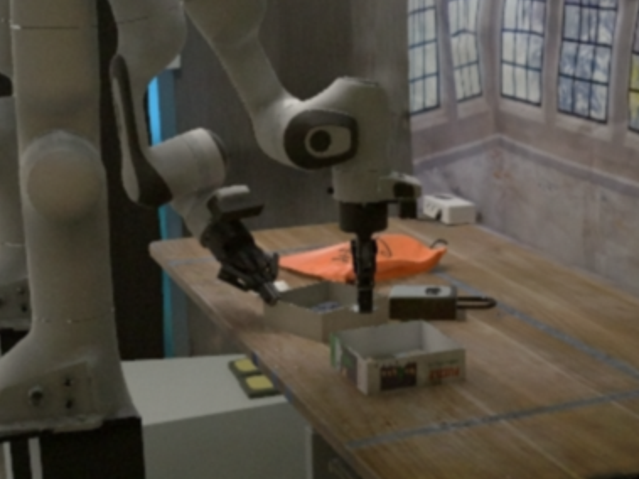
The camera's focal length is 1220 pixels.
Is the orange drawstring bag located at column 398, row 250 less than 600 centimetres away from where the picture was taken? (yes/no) yes
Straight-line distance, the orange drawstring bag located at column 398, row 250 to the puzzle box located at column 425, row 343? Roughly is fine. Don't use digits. fifty-four centimetres
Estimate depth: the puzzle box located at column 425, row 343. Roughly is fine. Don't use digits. one hundred ninety centimetres
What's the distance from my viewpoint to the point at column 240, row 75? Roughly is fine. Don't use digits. one hundred seventy-nine centimetres
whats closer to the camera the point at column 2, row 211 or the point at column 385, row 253 the point at column 2, row 211
